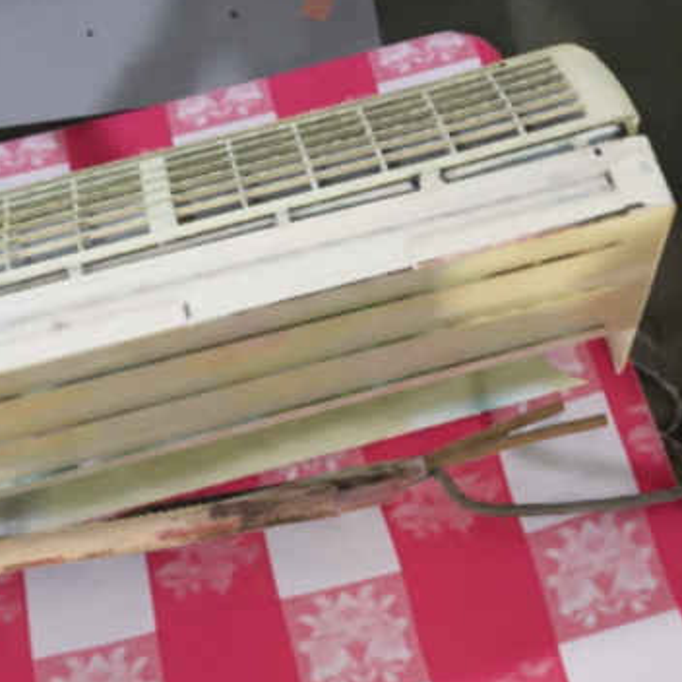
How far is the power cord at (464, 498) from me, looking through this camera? ~1071 mm.
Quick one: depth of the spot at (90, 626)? ~1122 mm.
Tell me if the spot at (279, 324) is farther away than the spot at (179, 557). No.
